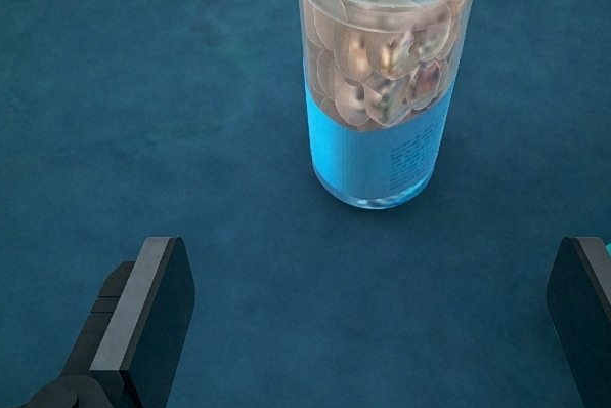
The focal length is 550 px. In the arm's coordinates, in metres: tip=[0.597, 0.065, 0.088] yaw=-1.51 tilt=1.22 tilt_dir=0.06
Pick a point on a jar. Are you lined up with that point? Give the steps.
Jar: at (426, 82)
Where the gripper would land if lowered straight down: (359, 340)
Gap right in the image ≈ 0.017 m
Gap up in the image ≈ 0.055 m
Image right, in the arm's axes = (cos(yaw), sin(yaw)) = (cos(-1.51), sin(-1.51)) = (0.061, -0.998)
Image up, in the arm's axes = (-sin(yaw), cos(yaw)) = (0.998, 0.061)
Move = gap right × image right + gap up × image up = 0.017 × (0.061, -0.998) + 0.055 × (0.998, 0.061) = (0.056, -0.014) m
Goal = tip + move = (0.597, 0.065) + (0.056, -0.014) = (0.653, 0.051) m
Length of the move = √(0.056² + (-0.014)²) = 0.058 m
Lined up (within 0.02 m)? 0.058 ≥ 0.02, so no
